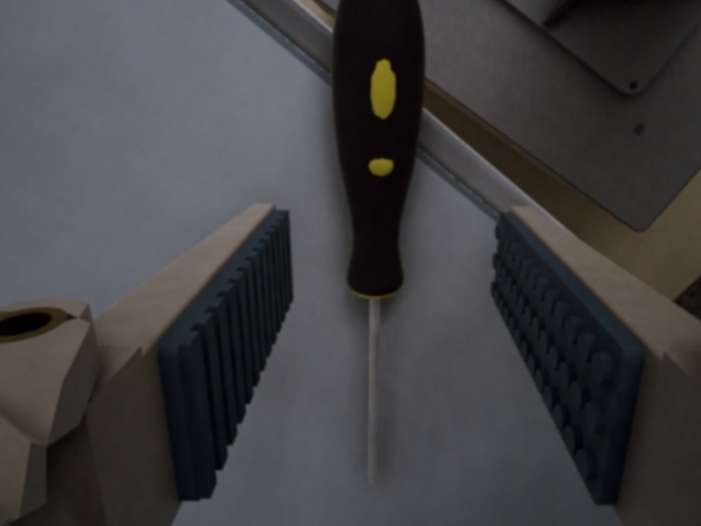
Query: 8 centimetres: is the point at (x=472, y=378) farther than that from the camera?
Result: yes
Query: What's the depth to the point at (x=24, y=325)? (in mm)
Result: Roughly 43 millimetres.
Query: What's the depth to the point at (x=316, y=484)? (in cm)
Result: Looks like 18.6 centimetres.
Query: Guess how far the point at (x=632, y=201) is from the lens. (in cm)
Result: Looks like 56.8 centimetres.
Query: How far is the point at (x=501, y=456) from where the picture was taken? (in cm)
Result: Depth: 17.7 centimetres.
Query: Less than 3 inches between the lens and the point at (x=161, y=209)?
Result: no
